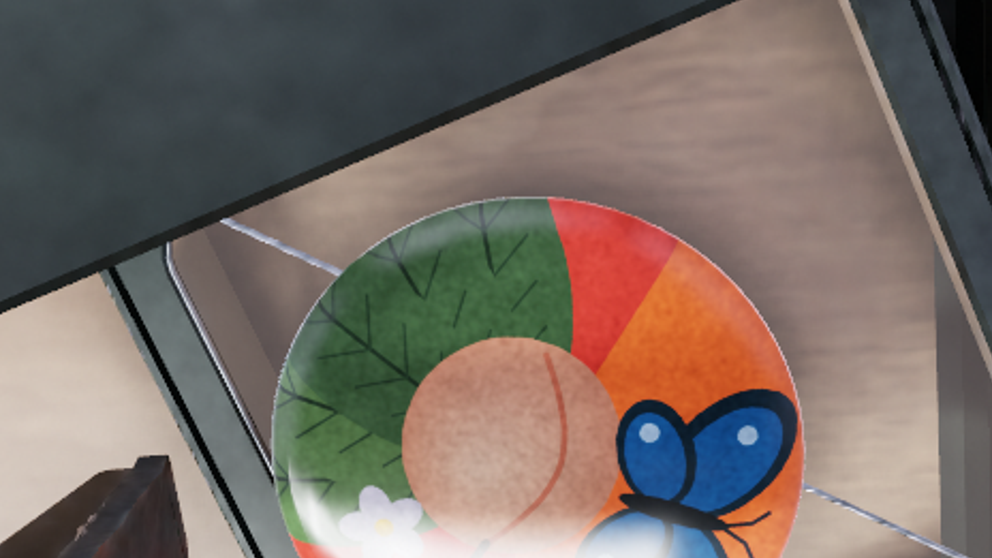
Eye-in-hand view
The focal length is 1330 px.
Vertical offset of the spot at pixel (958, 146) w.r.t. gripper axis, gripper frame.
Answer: 2 centimetres up.
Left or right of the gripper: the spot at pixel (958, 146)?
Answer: Right.
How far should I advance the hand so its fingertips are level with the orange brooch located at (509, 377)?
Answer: Approximately 1 centimetre.
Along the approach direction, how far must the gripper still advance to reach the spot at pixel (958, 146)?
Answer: Approximately 2 centimetres.
